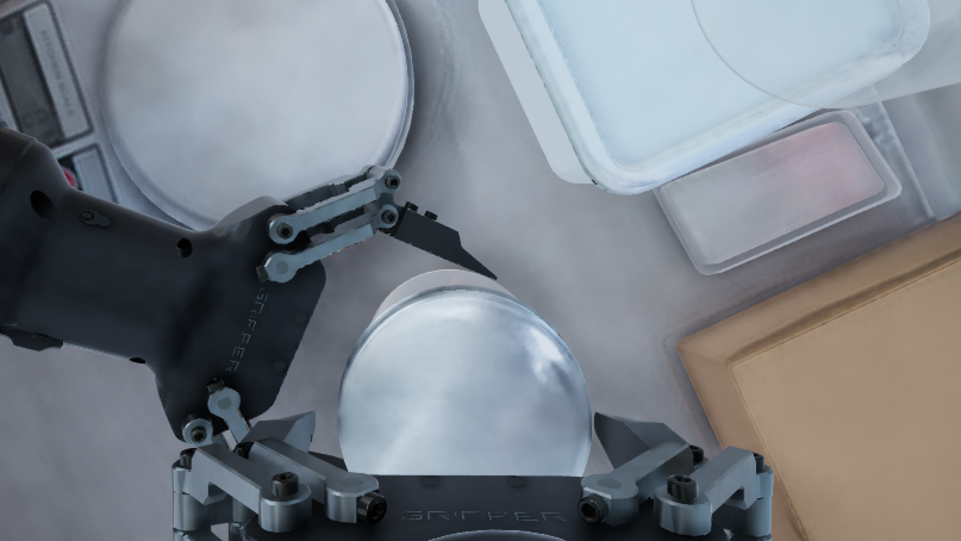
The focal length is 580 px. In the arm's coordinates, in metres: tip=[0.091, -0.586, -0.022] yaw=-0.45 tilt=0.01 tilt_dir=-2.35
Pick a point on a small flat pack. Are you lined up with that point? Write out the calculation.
Small flat pack: pixel (716, 197)
Where the gripper would land: (443, 371)
Gap right in the image ≈ 0.131 m
Gap up in the image ≈ 0.087 m
Image right, in the arm's axes = (cos(yaw), sin(yaw)) = (cos(-0.45), sin(-0.45)) = (0.900, -0.435)
Image up, in the arm's axes = (-sin(yaw), cos(yaw)) = (0.435, 0.900)
Move = gap right × image right + gap up × image up = 0.131 × (0.900, -0.435) + 0.087 × (0.435, 0.900) = (0.156, 0.021) m
Goal = tip + move = (0.091, -0.586) + (0.156, 0.021) = (0.247, -0.565) m
Distance to move = √(0.156² + 0.021²) = 0.157 m
Lined up (within 0.02 m)? 0.157 ≥ 0.02, so no
